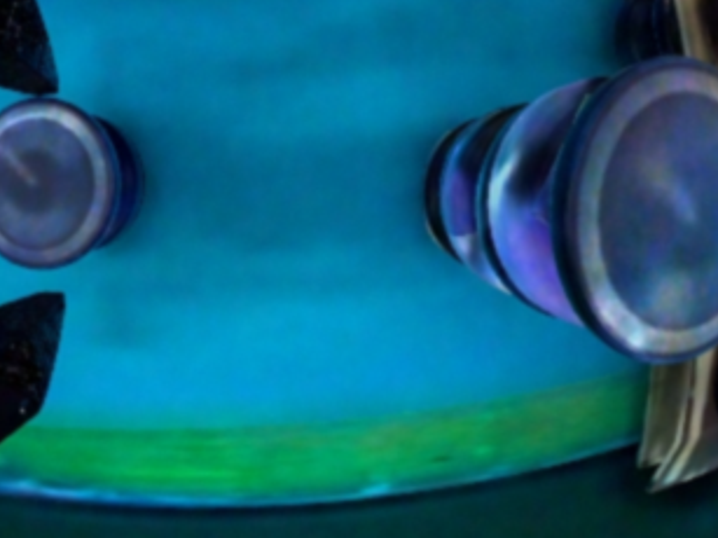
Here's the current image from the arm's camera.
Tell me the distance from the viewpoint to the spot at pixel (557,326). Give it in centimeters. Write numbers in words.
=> Twenty-three centimetres.
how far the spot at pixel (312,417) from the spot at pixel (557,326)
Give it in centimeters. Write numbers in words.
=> Eleven centimetres.
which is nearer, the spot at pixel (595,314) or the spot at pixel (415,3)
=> The spot at pixel (595,314).
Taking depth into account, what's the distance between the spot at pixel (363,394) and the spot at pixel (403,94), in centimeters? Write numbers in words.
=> Twelve centimetres.
